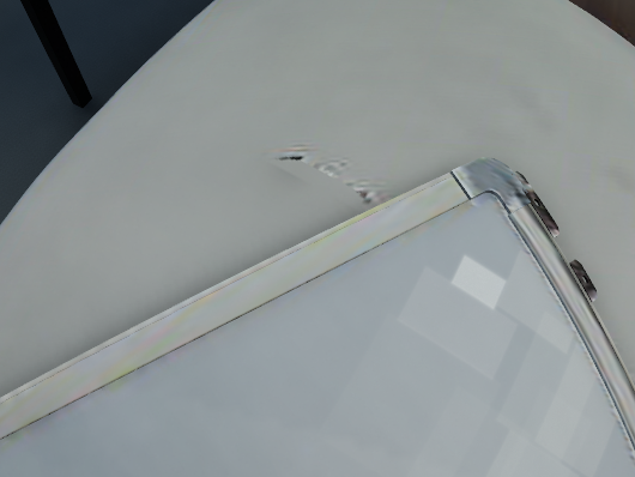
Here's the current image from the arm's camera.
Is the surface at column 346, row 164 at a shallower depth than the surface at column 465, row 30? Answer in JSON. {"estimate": true}
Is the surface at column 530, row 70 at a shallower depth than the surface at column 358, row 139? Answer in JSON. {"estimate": false}
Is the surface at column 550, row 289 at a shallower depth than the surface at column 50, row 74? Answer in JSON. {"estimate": true}
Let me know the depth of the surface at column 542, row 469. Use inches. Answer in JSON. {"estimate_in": 6.0}
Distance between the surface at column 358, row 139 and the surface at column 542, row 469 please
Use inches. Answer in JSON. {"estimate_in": 6.2}
